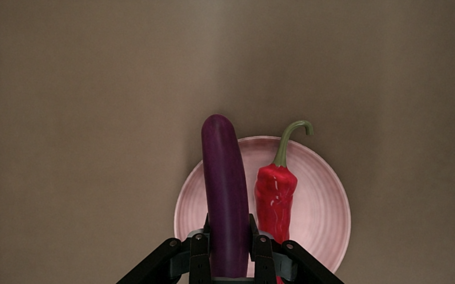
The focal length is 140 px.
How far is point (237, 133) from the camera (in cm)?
18.8
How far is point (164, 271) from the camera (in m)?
0.10
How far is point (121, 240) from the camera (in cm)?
19.1
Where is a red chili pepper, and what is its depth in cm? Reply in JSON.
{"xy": [271, 176], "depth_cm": 14.1}
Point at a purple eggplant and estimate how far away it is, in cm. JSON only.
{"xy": [225, 242], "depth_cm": 12.0}
